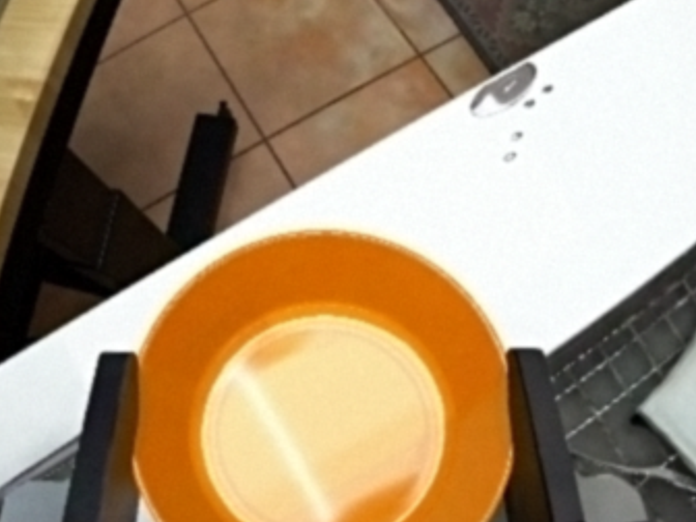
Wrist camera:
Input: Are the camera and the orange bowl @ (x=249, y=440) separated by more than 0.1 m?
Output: yep
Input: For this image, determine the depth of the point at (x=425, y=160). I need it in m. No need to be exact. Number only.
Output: 0.22
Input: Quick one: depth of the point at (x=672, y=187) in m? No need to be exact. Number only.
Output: 0.21
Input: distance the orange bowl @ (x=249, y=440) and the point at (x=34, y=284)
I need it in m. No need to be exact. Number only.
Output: 0.98
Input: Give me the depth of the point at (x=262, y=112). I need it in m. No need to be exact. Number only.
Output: 1.23
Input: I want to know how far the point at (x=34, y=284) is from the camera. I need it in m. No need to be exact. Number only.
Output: 0.99
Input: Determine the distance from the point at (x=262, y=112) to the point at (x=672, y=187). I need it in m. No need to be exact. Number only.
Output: 1.08
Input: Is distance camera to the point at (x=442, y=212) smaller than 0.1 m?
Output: nope
